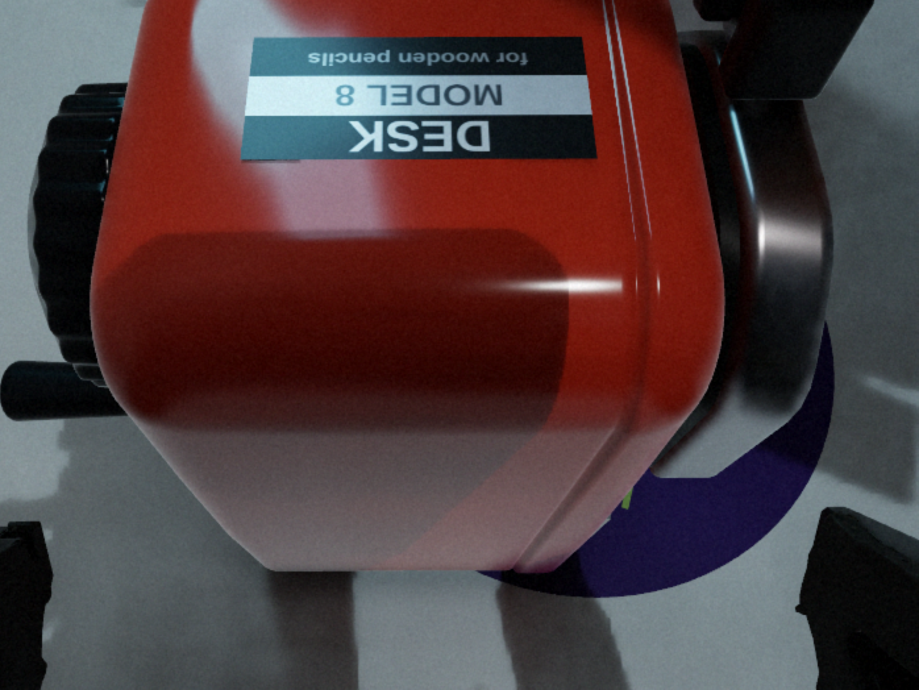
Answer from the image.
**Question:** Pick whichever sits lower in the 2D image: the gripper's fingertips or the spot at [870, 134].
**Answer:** The gripper's fingertips are lower in the 2D image.

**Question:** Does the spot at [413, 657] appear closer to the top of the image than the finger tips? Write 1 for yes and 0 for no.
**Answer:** 0.

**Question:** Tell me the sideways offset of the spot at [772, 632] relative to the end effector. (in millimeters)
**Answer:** Roughly 74 millimeters right.

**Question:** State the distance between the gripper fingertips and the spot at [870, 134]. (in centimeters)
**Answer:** About 19.7 centimeters from the spot at [870, 134].

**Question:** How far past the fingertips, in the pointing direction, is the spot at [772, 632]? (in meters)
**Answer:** It's 0.046 meters.

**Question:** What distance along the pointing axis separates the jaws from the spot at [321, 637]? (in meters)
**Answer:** 0.045 meters in the pointing direction.

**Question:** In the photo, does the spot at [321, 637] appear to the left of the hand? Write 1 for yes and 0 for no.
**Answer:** 1

